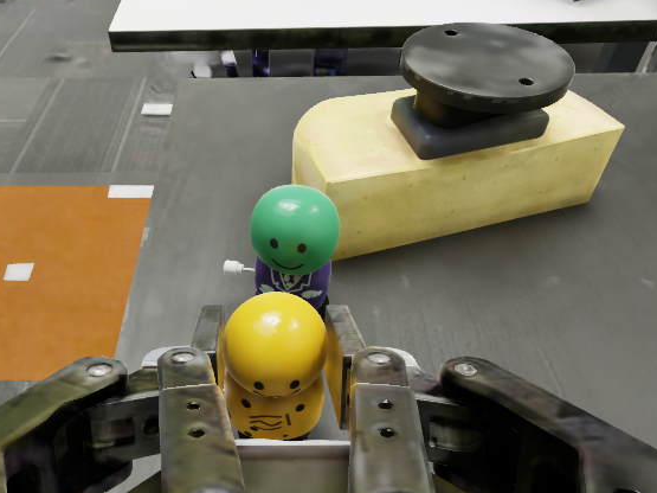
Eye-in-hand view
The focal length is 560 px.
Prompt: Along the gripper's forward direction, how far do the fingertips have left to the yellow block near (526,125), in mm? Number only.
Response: 86

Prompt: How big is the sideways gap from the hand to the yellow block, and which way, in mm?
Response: right 112

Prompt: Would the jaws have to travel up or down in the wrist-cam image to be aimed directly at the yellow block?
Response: up

